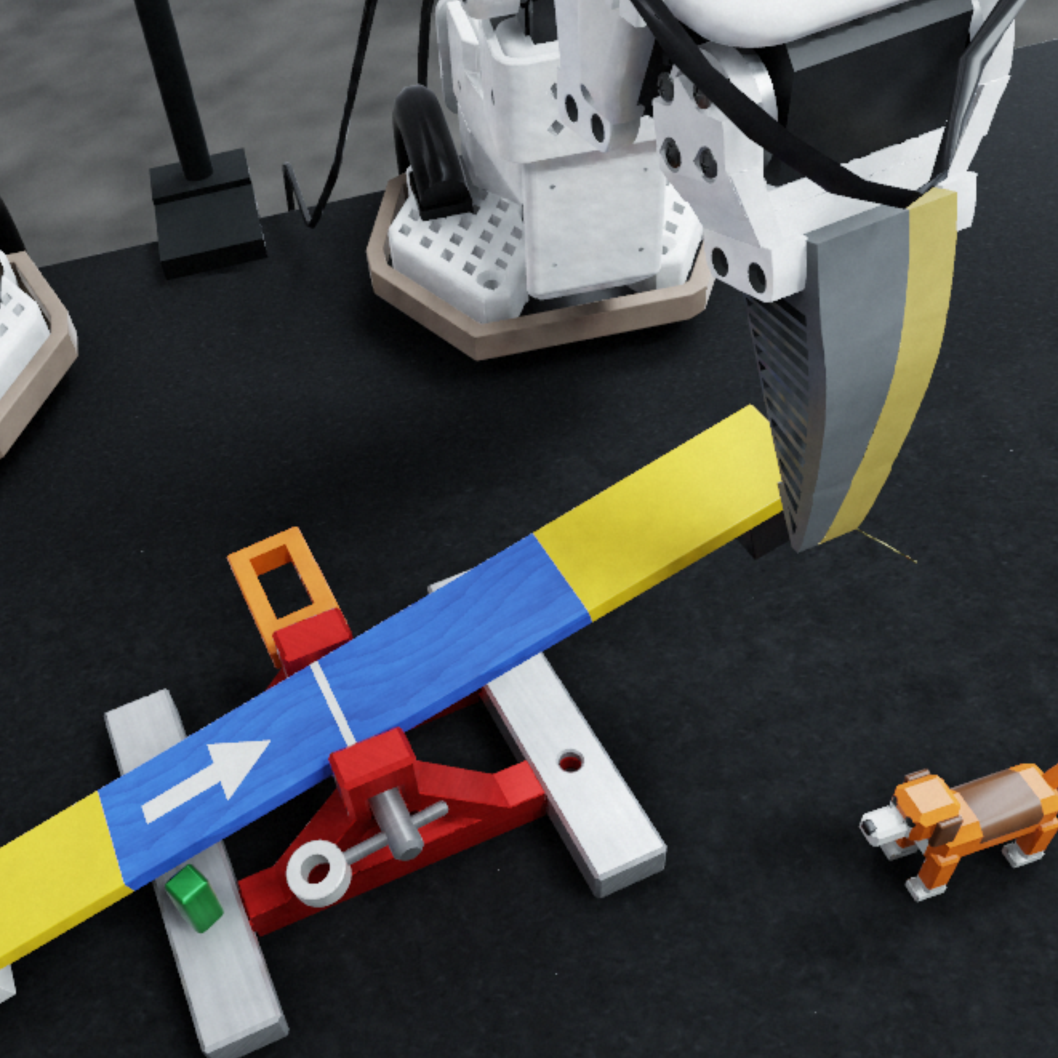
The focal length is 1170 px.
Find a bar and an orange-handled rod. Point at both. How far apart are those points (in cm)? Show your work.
Bar: pixel (599, 802), depth ≈ 27.1 cm
Orange-handled rod: pixel (296, 553), depth ≈ 29.6 cm
Difference in the image plane ≈ 9.2 cm
Depth difference = 29.6 - 27.1 = 2.5 cm
Total distance = √(difference in the image plane² + depth difference²) = √(9.2² + 2.5²) = 9.5 cm
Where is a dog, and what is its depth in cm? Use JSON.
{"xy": [1031, 805], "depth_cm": 24.4}
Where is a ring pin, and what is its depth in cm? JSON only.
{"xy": [335, 884], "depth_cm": 24.1}
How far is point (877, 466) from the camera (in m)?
0.208
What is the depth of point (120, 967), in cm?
27.3
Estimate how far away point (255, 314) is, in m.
0.428
